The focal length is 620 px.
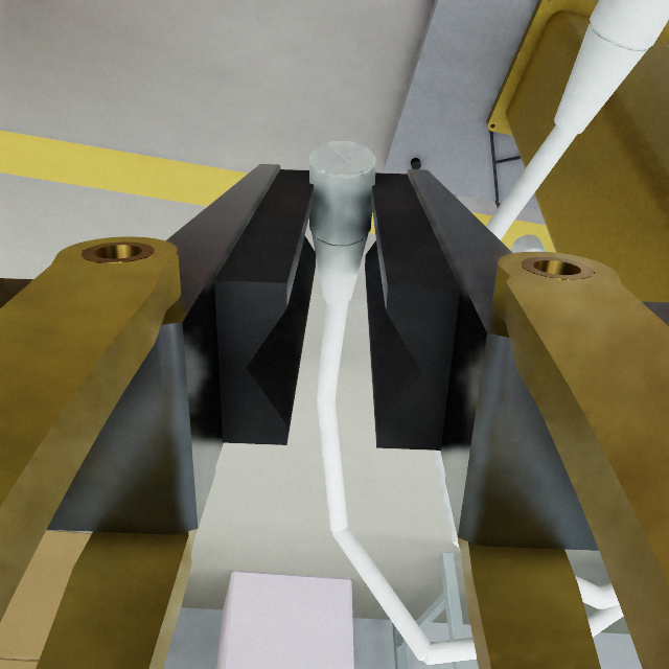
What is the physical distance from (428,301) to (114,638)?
0.042m

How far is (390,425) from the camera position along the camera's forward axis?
71 millimetres

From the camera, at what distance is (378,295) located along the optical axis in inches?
4.09

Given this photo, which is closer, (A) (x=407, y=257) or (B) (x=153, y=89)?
(A) (x=407, y=257)

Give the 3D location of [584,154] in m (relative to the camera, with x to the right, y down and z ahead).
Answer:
(0.266, -0.191, 0.662)

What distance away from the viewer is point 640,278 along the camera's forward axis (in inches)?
21.35

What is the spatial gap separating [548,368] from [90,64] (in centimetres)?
99.6

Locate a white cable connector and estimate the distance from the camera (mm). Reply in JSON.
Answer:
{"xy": [331, 170], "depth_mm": 108}

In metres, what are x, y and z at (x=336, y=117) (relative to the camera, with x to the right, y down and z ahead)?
(0.002, -0.330, 0.948)

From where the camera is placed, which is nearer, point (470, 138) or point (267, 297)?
point (267, 297)

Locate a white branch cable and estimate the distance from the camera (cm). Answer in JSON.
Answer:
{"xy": [558, 136], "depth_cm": 12.7}

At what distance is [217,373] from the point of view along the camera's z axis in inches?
2.68

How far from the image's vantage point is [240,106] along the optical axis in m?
0.933

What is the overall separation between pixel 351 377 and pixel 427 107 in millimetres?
690

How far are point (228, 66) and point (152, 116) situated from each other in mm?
147

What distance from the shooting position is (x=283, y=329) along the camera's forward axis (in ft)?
0.286

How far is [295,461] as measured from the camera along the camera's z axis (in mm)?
1709

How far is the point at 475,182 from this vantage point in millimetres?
994

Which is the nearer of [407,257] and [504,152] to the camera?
[407,257]
